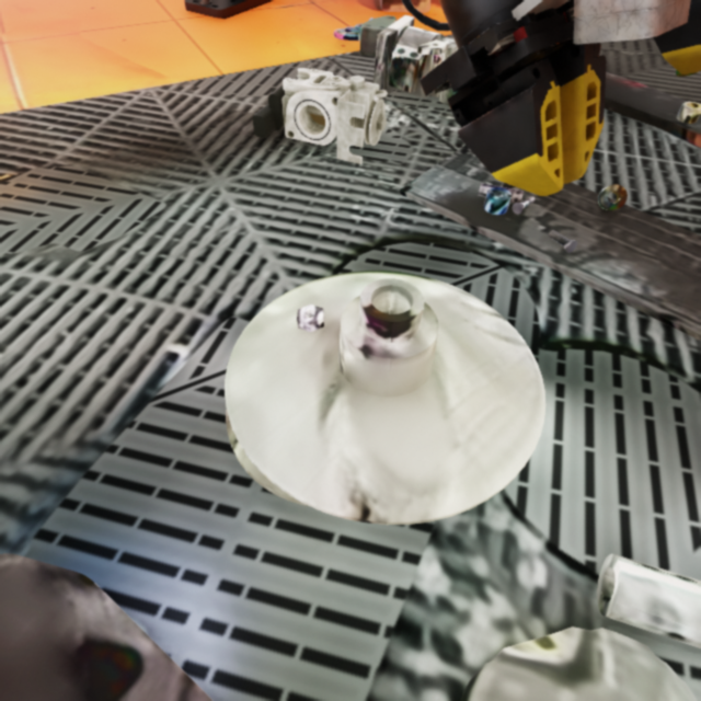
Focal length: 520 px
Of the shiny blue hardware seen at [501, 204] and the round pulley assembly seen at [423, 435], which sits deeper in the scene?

the shiny blue hardware

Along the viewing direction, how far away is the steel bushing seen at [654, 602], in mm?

approximately 194 mm

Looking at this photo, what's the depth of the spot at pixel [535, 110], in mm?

approximately 290 mm

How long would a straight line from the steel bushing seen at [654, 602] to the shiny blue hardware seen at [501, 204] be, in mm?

approximately 279 mm

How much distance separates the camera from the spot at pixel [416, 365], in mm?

approximately 198 mm

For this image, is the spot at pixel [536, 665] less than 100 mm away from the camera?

no

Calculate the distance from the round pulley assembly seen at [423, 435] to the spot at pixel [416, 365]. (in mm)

approximately 27 mm

